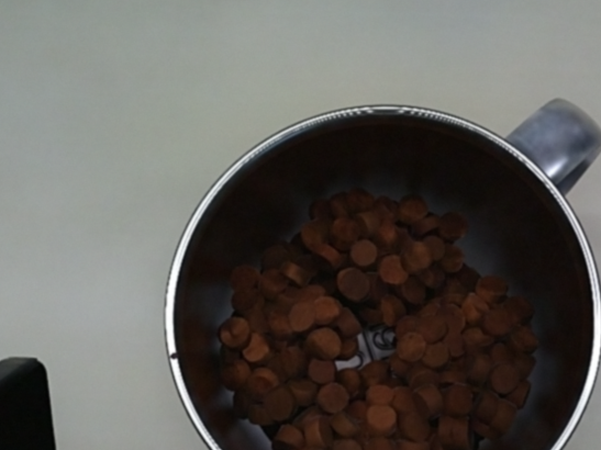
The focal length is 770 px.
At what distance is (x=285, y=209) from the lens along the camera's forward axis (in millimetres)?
192

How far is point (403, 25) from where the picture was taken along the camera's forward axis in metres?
0.25

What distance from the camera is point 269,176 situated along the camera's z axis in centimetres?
16.7

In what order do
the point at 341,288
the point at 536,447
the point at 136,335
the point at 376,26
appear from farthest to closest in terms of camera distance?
the point at 376,26 > the point at 136,335 > the point at 341,288 > the point at 536,447

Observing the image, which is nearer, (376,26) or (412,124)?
(412,124)

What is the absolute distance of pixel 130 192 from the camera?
9.44 inches

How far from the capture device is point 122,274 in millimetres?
233

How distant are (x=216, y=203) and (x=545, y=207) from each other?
0.216ft

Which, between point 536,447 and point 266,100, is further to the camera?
point 266,100

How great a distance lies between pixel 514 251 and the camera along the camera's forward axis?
0.18 m

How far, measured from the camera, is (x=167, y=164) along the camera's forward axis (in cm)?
24.2

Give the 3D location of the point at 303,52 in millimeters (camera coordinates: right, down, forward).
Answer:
(1, -55, 250)

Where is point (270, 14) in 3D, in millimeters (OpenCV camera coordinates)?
(-9, -68, 254)

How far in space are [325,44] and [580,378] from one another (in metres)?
0.15

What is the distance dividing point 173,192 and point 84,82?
48mm

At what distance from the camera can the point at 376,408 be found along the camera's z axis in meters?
0.17

